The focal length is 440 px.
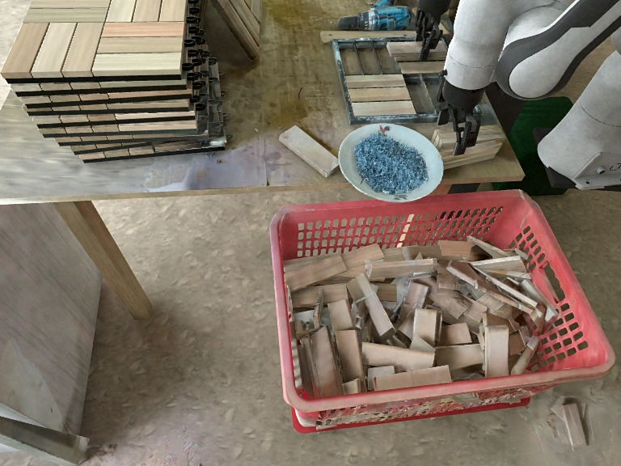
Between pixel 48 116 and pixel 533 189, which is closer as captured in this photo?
pixel 48 116

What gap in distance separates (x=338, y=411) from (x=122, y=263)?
0.82 metres

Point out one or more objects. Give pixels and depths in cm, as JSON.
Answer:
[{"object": "wooden tile", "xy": [120, 109], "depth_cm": 81.5}, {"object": "white plate", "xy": [382, 128], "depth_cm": 96.5}, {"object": "red plastic basket", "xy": [597, 360], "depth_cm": 82.3}]

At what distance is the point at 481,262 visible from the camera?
1.04 metres

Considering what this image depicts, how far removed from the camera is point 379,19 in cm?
118.9

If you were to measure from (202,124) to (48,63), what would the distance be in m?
0.28

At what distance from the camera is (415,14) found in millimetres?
1285

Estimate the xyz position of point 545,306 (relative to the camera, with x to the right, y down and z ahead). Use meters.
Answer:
(0.503, 0.157, 0.941)

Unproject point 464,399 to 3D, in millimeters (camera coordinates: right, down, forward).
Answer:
(304, 328, 868)

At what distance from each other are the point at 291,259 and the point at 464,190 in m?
0.90

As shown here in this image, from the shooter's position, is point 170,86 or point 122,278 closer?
point 170,86

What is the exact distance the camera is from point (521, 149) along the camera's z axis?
5.642ft

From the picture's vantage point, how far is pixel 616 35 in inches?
27.20

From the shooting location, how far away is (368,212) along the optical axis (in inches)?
38.32

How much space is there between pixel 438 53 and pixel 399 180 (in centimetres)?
44.7

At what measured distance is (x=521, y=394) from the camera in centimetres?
97.9

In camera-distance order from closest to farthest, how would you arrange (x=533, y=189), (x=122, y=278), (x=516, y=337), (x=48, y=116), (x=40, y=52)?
(x=40, y=52) → (x=48, y=116) → (x=516, y=337) → (x=122, y=278) → (x=533, y=189)

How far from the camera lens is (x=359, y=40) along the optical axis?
117.0 centimetres
